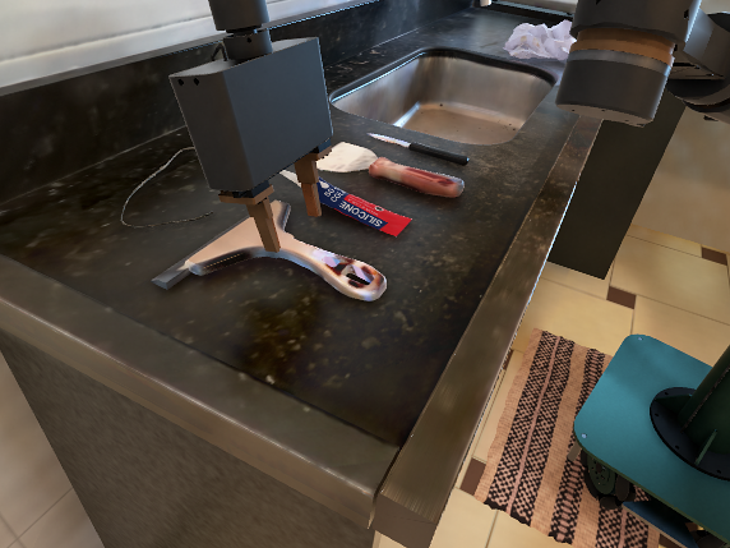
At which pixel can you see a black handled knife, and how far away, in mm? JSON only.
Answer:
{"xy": [423, 148], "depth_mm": 728}

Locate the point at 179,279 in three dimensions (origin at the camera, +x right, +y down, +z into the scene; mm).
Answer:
(-171, 5, 468)

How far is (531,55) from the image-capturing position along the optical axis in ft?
3.978

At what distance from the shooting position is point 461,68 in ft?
4.166

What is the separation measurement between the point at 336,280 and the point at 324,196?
0.492 feet

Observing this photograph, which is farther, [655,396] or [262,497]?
[655,396]

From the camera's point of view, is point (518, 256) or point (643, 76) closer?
point (643, 76)

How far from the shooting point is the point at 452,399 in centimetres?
35.4

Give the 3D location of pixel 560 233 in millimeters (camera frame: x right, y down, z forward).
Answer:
(793, -165, 2009)

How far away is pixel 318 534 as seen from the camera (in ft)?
1.574

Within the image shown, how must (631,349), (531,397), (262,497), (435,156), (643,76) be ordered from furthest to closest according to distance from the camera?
(531,397)
(631,349)
(435,156)
(262,497)
(643,76)

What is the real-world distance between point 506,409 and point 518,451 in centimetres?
14.0

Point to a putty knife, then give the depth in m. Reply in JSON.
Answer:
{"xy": [415, 180], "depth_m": 0.634}

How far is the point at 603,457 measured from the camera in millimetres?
1092

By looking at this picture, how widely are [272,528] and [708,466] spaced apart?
3.370 ft

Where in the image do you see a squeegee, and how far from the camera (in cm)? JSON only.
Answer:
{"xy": [217, 251], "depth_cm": 48.7}

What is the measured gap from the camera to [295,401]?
1.128 feet

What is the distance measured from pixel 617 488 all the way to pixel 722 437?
25.3cm

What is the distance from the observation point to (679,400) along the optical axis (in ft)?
3.847

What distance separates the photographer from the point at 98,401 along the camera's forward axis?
566mm
